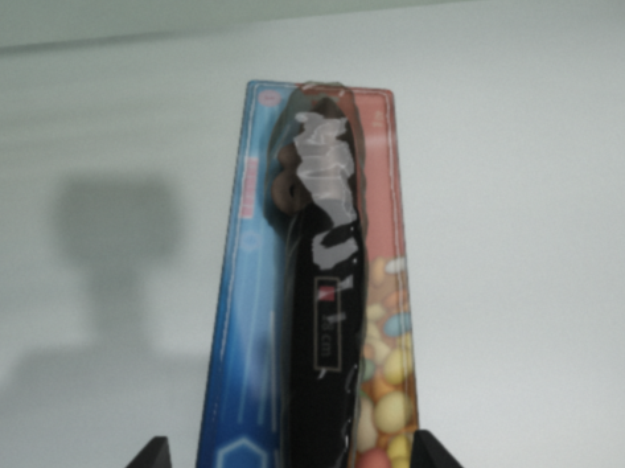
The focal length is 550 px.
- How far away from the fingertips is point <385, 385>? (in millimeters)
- 79mm
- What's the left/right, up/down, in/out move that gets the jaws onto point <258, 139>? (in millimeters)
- left by 15mm; up by 25mm; forward by 160mm
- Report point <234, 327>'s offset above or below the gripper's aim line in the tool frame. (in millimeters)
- down by 23mm
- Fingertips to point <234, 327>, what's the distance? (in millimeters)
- 85mm
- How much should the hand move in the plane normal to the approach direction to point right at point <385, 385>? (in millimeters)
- right by 34mm; down by 36mm
